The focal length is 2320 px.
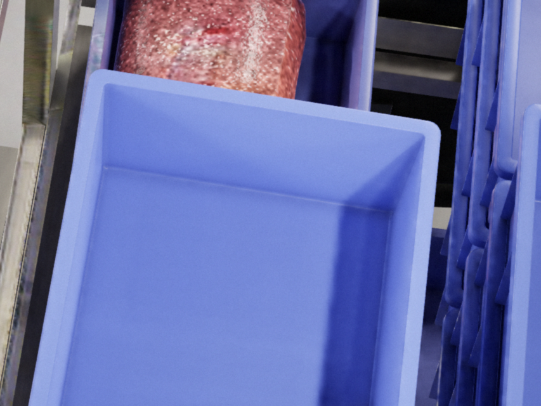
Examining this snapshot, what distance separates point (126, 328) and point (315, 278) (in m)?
0.208

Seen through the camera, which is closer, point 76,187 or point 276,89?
point 76,187

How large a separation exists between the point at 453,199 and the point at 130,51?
1.520 ft

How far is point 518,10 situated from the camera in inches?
102.72

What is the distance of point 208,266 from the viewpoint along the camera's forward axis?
2432mm

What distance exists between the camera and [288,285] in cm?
243.2

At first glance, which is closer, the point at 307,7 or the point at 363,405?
the point at 363,405

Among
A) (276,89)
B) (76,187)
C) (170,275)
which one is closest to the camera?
(76,187)

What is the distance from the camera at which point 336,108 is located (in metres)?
2.347

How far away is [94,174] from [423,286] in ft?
1.195

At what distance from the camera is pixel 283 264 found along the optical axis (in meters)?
2.442

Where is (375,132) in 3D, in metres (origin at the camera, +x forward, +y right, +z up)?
(2.353, 0.107, 0.072)

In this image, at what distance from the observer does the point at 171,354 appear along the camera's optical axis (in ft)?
7.809

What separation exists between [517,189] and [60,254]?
462 millimetres

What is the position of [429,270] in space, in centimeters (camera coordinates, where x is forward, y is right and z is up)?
(354.7, 24.2, -10.3)

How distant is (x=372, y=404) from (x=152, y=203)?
0.319 m

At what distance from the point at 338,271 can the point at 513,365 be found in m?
0.288

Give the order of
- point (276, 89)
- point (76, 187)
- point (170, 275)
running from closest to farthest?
1. point (76, 187)
2. point (170, 275)
3. point (276, 89)

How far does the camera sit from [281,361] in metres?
2.390

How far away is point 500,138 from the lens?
99.63 inches

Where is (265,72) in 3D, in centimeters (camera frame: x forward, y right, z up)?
(295.7, -0.6, 16.7)

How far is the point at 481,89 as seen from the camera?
2755mm

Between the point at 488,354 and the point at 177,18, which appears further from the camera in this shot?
the point at 177,18
